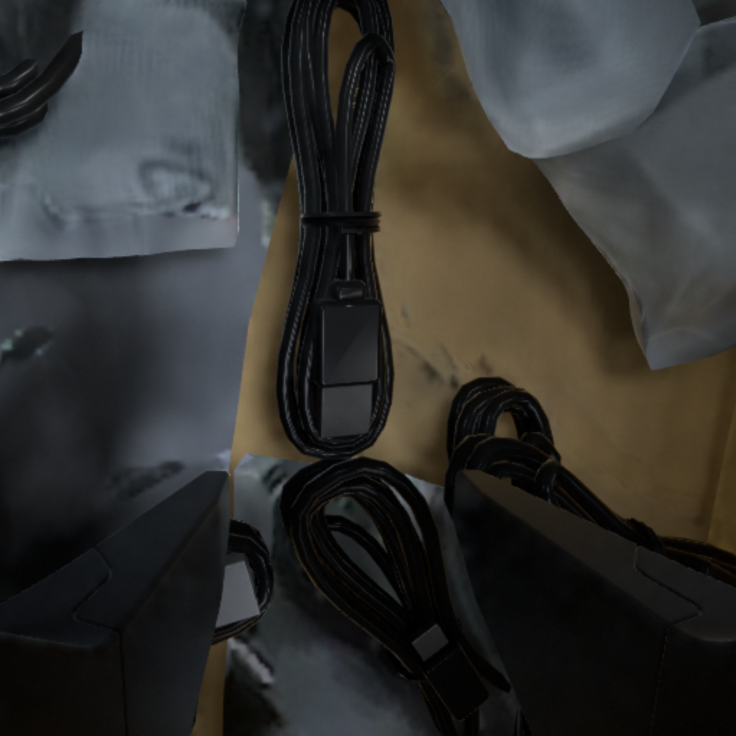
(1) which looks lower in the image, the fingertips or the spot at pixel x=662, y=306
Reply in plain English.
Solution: In the image, the fingertips appear lower than the spot at pixel x=662, y=306.
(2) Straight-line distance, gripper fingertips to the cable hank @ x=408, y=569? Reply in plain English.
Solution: The cable hank @ x=408, y=569 is located 3 cm from the end effector's fingertips.
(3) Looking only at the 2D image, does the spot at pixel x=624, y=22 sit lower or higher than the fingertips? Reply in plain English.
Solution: In the 2D image, the spot at pixel x=624, y=22 appears higher than the fingertips.
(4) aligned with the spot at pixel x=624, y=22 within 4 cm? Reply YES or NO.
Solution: NO
